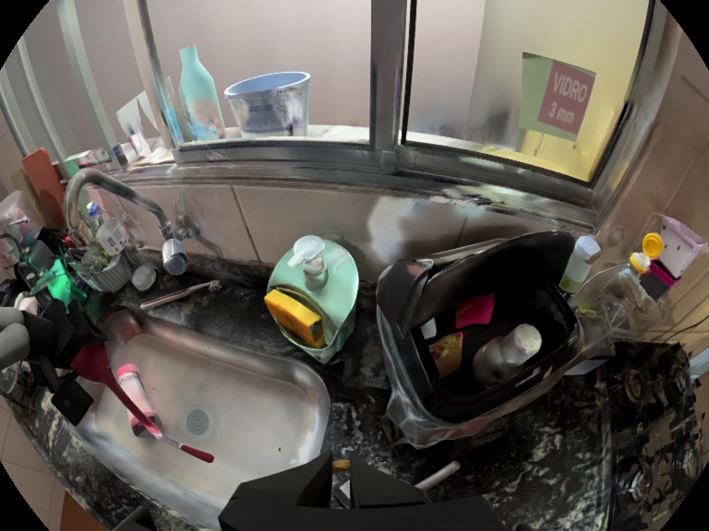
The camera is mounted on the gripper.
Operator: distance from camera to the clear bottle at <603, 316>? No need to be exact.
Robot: 22 centimetres
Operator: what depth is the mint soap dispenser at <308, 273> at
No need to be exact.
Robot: 31 centimetres
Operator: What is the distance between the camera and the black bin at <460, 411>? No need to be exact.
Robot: 18 centimetres
